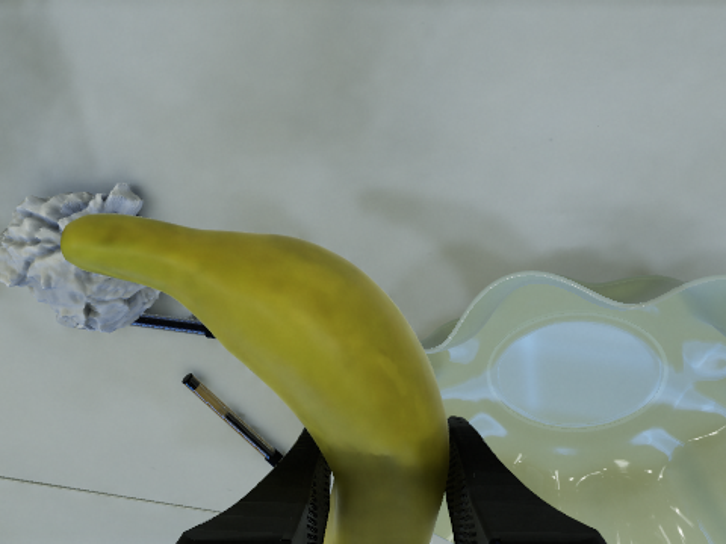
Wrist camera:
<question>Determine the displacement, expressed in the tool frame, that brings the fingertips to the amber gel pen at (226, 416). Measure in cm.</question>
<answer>10.3 cm left, 9.4 cm down and 15.9 cm forward.</answer>
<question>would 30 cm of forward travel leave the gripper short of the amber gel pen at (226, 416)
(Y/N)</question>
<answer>N.</answer>
